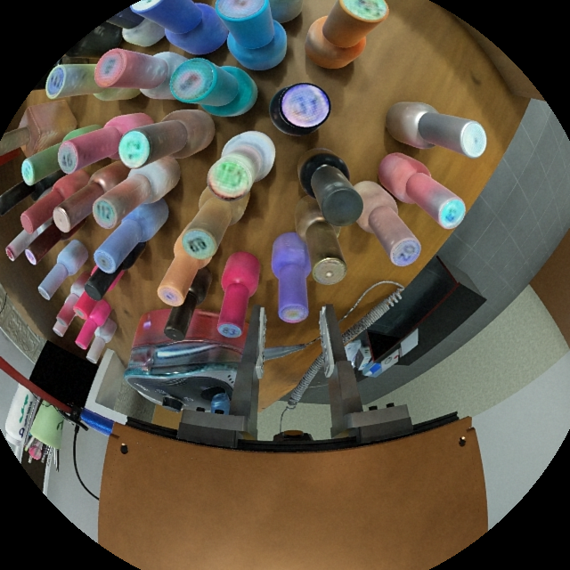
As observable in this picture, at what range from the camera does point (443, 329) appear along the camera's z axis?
50.12 inches

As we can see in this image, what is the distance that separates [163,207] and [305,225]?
0.114m

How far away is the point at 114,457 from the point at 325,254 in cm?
13.4

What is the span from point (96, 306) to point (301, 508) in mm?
323

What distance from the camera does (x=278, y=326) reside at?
26.9 cm

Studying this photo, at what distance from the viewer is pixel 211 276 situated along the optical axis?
0.206 metres

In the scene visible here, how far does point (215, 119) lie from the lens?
115 millimetres

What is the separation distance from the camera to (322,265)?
0.108 meters

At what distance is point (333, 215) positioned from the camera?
0.089m

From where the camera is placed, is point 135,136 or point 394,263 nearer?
point 135,136

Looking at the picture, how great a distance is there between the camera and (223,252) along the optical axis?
19.2 centimetres

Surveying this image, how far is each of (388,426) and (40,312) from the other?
2.123 feet

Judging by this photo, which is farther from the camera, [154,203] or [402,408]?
[154,203]

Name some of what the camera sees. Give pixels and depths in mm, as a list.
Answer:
- silver nail polish bottle [398, 114]: 93 mm

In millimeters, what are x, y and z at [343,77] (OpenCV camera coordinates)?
(38, -134, 93)

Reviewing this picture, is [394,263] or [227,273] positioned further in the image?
[227,273]

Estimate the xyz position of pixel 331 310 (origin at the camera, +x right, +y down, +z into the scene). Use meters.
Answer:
(0.027, 0.015, 0.124)

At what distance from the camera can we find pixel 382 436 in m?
0.064
